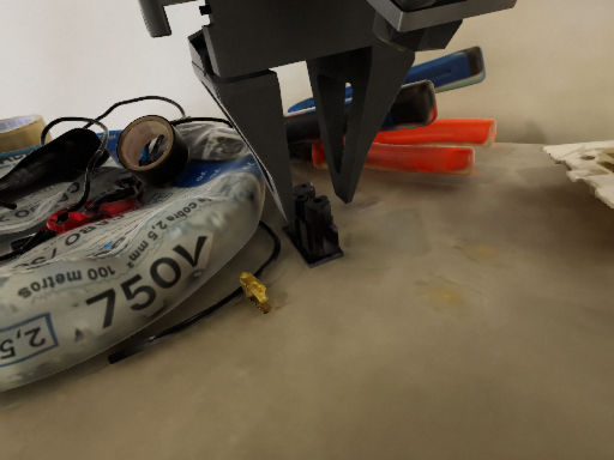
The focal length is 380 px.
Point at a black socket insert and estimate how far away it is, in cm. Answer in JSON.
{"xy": [307, 231], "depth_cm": 17.4}
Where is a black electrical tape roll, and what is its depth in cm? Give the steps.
Position in the image: (124, 147)
Edge pixels: (127, 125), (177, 175)
Size in pixels = √((177 - 127)² + (175 - 125)²) = 71 px
Actual size ≈ 4.5 cm
Depth = focal length × actual size / size in pixels = 380 × 4.5 / 71 = 24.1 cm
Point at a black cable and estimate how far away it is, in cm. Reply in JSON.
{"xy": [198, 318], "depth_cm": 15.3}
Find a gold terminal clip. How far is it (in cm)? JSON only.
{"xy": [248, 284], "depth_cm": 15.6}
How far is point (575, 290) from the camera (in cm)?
14.0
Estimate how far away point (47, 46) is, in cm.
55.1
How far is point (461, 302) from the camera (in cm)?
14.4
